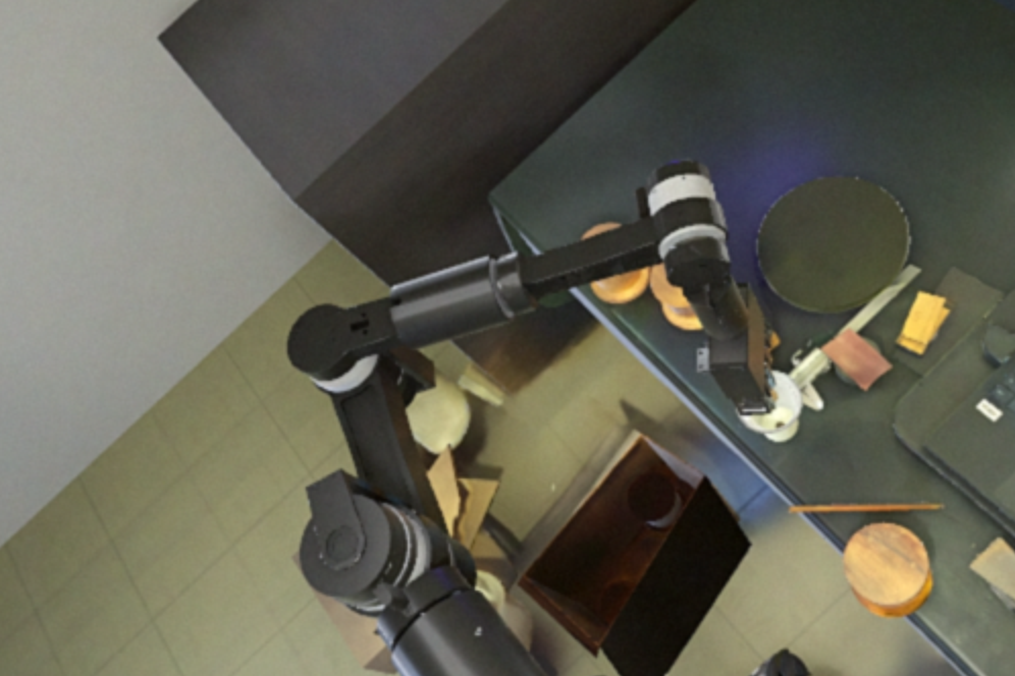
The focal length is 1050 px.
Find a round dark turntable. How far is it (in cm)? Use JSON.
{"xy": [806, 265], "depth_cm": 138.1}
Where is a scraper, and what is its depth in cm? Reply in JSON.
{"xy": [1009, 581], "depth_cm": 114.8}
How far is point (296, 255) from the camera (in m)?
2.659
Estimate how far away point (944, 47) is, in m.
1.453
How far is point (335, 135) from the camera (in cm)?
158.4
